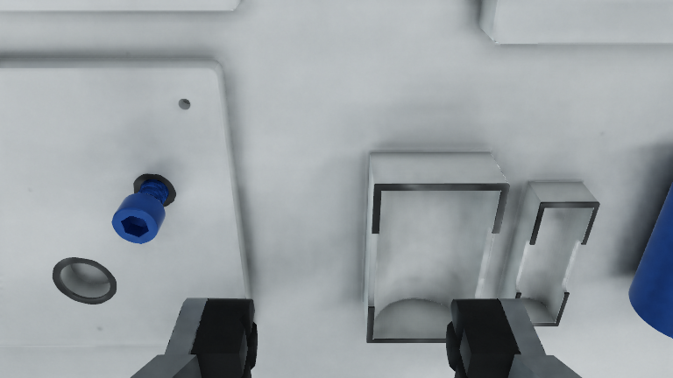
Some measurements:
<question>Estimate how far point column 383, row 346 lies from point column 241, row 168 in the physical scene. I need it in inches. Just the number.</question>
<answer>3.9</answer>
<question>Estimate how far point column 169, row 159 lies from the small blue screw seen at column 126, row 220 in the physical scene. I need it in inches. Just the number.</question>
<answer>0.9</answer>
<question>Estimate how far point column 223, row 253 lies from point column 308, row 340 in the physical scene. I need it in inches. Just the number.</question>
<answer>2.4</answer>
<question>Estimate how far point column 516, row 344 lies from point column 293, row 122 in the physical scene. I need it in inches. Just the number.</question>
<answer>3.5</answer>
